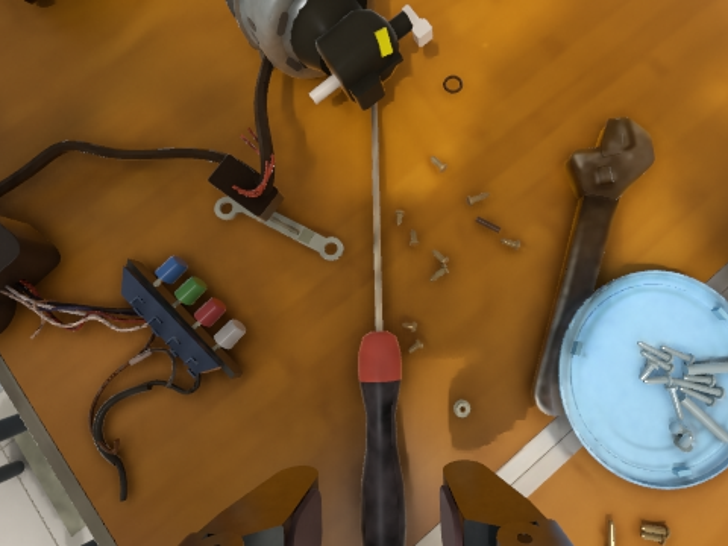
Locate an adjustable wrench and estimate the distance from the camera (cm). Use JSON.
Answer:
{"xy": [589, 182], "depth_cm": 22.5}

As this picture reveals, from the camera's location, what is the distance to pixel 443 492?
0.153 m

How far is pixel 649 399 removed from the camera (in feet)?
0.675

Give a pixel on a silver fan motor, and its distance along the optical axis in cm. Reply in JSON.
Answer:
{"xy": [360, 67], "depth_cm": 21.5}

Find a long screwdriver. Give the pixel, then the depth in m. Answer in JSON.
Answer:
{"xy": [382, 357], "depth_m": 0.211}

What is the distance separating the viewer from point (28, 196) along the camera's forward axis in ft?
0.952

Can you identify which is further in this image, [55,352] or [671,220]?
[55,352]

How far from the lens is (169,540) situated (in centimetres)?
23.8

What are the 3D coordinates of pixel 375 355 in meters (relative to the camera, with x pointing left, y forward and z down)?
(-0.008, 0.212, 0.047)

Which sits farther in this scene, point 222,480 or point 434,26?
point 434,26

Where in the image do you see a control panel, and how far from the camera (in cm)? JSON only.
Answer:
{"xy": [203, 360], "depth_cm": 23.5}

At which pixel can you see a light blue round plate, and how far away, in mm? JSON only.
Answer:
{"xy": [657, 299], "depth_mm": 210}

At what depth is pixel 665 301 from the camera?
21.0 centimetres

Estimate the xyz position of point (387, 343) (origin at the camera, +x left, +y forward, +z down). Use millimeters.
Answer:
(-15, 214, 41)

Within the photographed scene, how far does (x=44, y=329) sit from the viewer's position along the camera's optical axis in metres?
0.271

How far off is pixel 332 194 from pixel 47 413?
22.5 centimetres

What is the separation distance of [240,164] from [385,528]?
212 mm

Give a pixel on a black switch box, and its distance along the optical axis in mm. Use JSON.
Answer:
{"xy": [12, 254], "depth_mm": 252}

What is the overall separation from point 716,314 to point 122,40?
17.77 inches

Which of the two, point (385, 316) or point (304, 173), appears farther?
point (304, 173)

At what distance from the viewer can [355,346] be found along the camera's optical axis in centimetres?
24.2

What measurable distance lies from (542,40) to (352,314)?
24.1cm

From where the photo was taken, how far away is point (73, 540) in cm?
95.2
